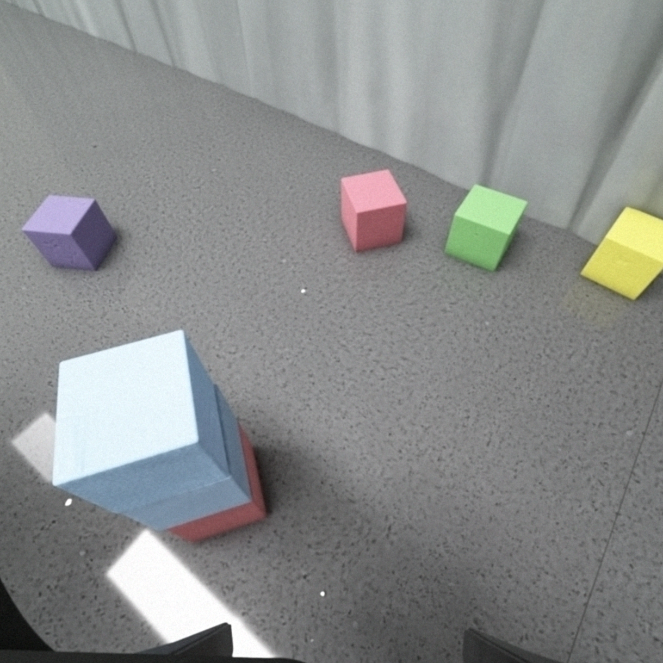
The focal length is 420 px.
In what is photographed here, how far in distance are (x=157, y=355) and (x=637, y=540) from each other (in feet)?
1.090

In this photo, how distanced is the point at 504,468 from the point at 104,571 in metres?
0.293

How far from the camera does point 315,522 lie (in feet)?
0.995

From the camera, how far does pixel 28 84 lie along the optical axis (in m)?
0.678

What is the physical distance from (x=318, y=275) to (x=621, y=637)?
1.165 feet

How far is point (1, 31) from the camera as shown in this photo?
80.0 centimetres

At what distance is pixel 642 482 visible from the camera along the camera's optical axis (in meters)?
0.313

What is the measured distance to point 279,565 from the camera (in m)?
0.289

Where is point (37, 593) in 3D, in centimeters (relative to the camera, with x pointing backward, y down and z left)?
(-28.4, 17.4, 19.6)

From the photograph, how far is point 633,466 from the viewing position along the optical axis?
31.9 centimetres

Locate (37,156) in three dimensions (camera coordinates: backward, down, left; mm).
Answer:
(-564, -235, 395)

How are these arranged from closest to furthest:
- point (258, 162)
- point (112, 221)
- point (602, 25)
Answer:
point (602, 25), point (112, 221), point (258, 162)

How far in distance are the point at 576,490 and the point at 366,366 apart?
182 millimetres

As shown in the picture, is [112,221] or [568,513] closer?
[568,513]

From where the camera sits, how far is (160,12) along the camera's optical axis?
630 millimetres

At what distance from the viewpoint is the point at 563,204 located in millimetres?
440

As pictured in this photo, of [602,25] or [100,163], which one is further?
[100,163]
